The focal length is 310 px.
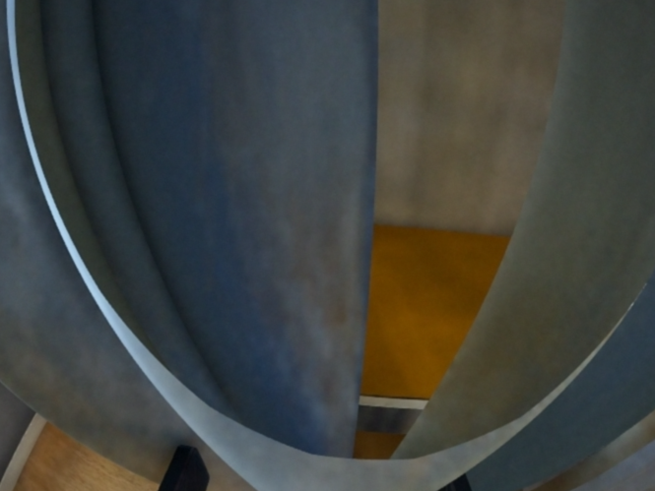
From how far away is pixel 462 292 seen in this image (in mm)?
688

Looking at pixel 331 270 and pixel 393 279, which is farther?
pixel 393 279

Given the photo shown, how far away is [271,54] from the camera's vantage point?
0.205 ft

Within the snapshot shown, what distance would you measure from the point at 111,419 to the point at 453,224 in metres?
0.96

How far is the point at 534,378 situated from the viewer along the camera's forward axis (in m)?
0.03

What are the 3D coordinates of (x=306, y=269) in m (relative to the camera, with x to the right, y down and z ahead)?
(-0.007, 0.008, 0.106)

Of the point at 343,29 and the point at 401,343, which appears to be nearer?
the point at 343,29

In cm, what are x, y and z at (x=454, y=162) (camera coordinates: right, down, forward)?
(35.5, -23.5, 79.4)

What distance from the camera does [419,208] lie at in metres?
0.90

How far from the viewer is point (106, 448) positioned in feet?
0.20

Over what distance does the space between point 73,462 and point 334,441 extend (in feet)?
5.02

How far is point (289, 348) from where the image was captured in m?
0.12

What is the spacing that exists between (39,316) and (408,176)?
880 mm

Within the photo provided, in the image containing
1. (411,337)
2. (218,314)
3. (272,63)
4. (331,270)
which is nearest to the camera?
(272,63)

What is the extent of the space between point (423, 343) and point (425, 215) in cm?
45.2

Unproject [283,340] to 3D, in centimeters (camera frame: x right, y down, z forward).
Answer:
(-1.7, 3.5, 11.0)

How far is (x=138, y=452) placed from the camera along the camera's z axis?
0.231ft

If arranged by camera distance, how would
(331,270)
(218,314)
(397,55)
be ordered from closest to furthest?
(218,314), (331,270), (397,55)

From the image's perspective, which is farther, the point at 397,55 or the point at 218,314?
the point at 397,55

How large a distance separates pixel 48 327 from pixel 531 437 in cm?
31.7

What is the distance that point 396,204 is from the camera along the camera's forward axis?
0.90 m

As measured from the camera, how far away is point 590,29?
0.03 meters
